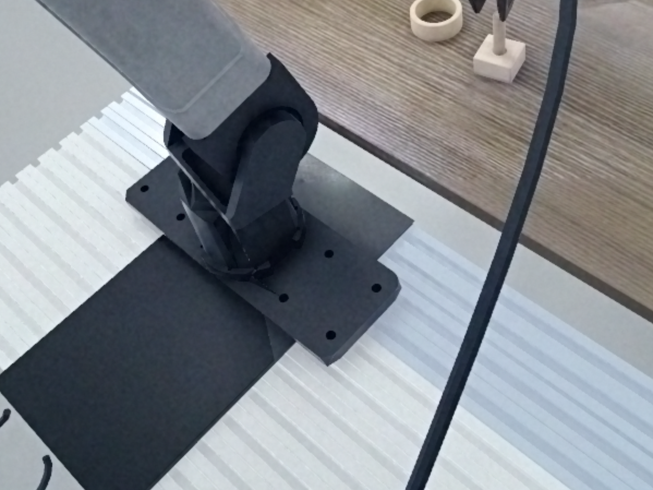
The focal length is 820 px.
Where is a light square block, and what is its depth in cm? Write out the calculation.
Location: (482, 64)
Endpoints: (477, 52), (521, 64)
Apparent span = √((521 − 477)² + (64 − 52)²) = 46 px
Real span ≈ 3.4 cm
Distance = focal length × real span ÷ apparent span = 820 × 3.4 ÷ 46 = 60.6 cm
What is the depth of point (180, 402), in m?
0.476
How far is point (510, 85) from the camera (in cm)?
59.8
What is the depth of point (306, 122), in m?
0.446
